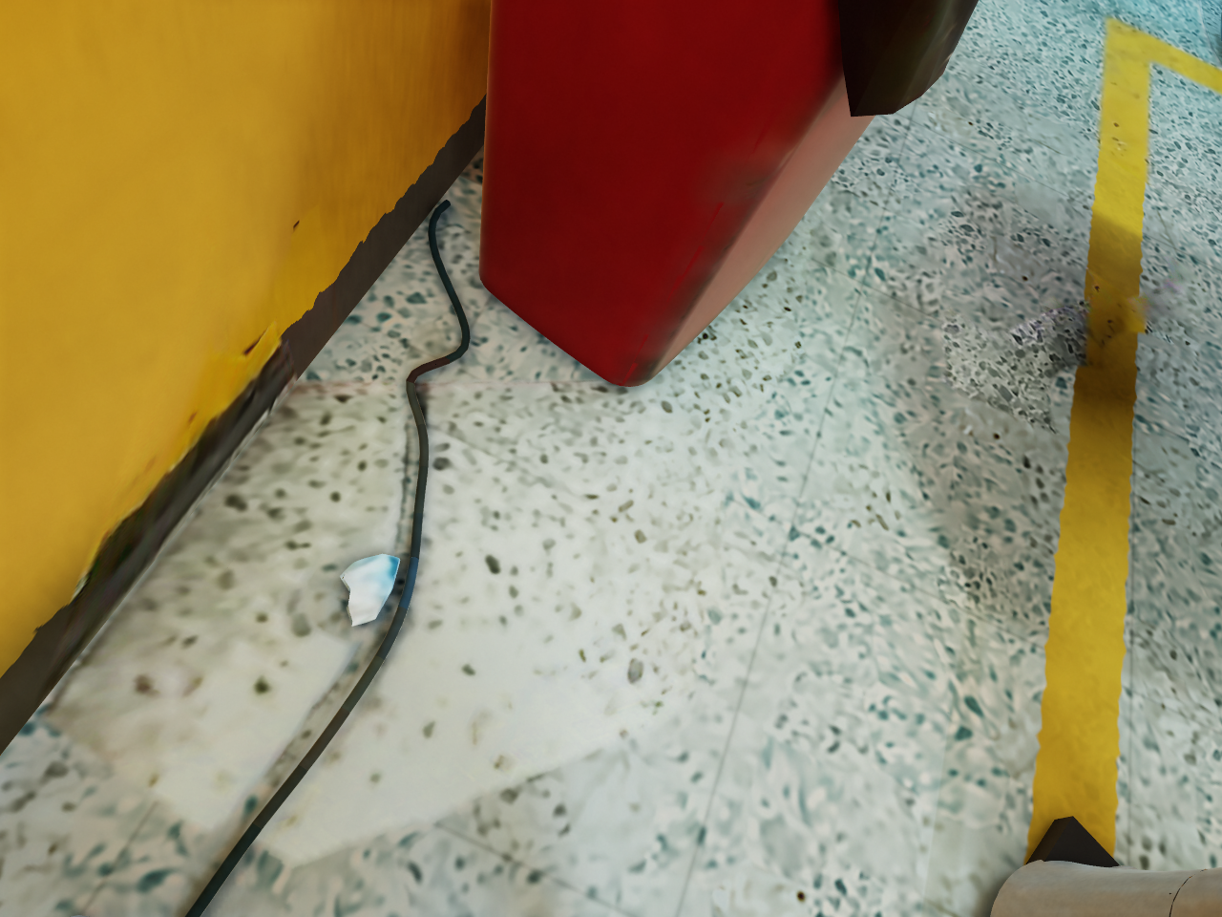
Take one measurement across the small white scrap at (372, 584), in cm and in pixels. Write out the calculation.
Real span: about 4.0 cm
Opposite edges: (366, 557), (379, 611)
Span in the image = sqrt((379 - 366)^2 + (611 - 557)^2) = 56 px
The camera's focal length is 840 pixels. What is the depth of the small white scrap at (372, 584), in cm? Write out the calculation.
Distance = focal length * real span / span in the image = 840 * 4.0 / 56 = 60.0 cm
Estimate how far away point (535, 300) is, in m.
0.738
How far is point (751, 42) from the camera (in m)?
0.460
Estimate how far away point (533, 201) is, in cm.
65.3
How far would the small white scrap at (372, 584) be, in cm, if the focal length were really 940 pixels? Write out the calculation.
Distance = focal length * real span / span in the image = 940 * 4.0 / 56 = 67.1 cm
